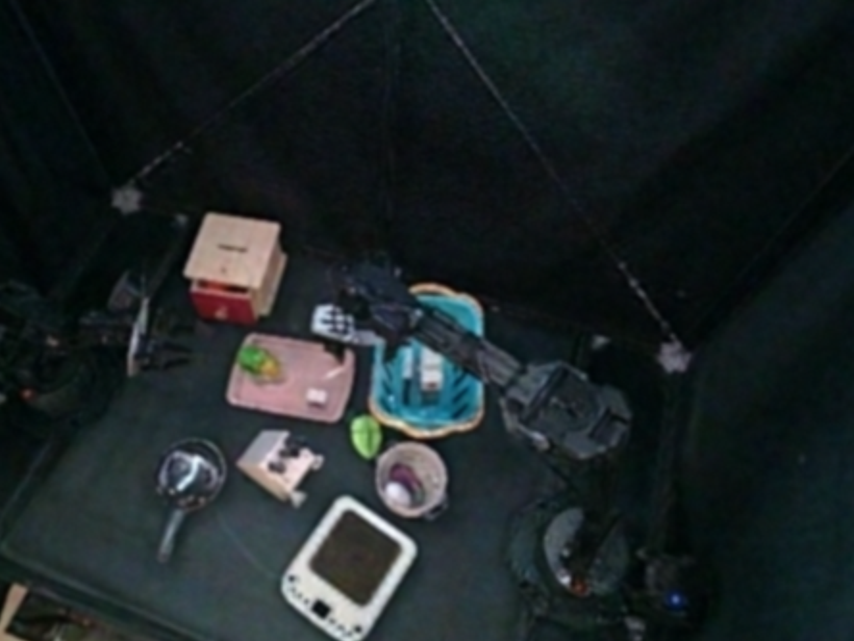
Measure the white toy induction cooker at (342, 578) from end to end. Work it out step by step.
True size ≈ 17.9 cm
Edge pixels: (313, 620), (383, 521)
Size in pixels = sqrt((383 - 313)^2 + (620 - 521)^2) = 121 px
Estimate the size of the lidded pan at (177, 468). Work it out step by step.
True size ≈ 11.8 cm
Edge pixels: (151, 475), (223, 475)
Size in pixels = 223 - 151 = 72 px
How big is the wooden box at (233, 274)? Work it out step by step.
True size ≈ 19.6 cm
Edge pixels: (227, 319), (242, 219)
Size in pixels = sqrt((242 - 227)^2 + (319 - 219)^2) = 101 px
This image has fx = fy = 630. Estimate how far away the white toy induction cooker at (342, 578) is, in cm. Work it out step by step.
Distance = focal length * true size / size in pixels = 630 * 17.9 / 121 = 93.2 cm
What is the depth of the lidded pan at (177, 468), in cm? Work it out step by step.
Distance = focal length * true size / size in pixels = 630 * 11.8 / 72 = 103.2 cm
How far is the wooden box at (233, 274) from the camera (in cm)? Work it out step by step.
Distance = focal length * true size / size in pixels = 630 * 19.6 / 101 = 122.3 cm
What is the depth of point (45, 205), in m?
1.17
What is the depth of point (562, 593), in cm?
94.2
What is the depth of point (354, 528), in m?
1.01
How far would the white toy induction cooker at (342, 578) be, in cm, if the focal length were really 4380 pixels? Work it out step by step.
Distance = focal length * true size / size in pixels = 4380 * 17.9 / 121 = 648.0 cm
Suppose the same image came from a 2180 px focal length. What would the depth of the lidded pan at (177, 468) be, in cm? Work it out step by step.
Distance = focal length * true size / size in pixels = 2180 * 11.8 / 72 = 357.3 cm
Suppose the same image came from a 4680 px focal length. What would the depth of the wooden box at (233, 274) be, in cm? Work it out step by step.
Distance = focal length * true size / size in pixels = 4680 * 19.6 / 101 = 908.2 cm
